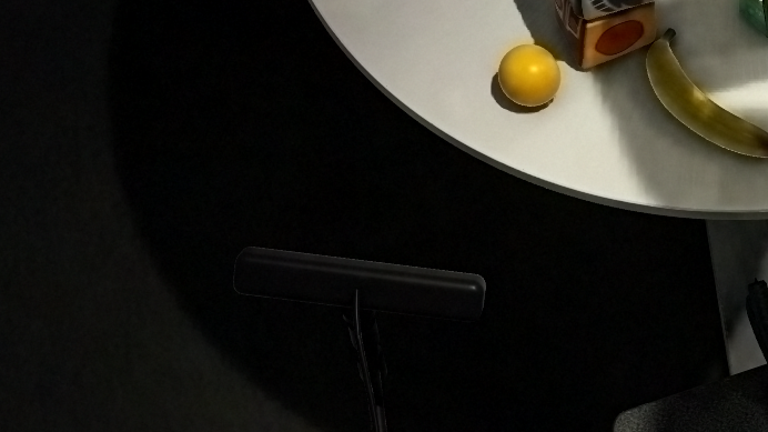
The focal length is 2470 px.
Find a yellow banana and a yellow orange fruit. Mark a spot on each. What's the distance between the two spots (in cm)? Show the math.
Yellow banana: pixel (662, 54), depth ≈ 244.8 cm
Yellow orange fruit: pixel (522, 80), depth ≈ 241.5 cm
Gap across the image ≈ 13.9 cm
Depth gap = 244.8 − 241.5 = 3.3 cm
Straight-line distance = √(gap across the image² + depth gap²) = √(13.9² + 3.3²) = 14.3 cm
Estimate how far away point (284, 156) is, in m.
3.277
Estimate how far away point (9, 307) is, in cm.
314.9
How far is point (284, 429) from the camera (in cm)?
305.3
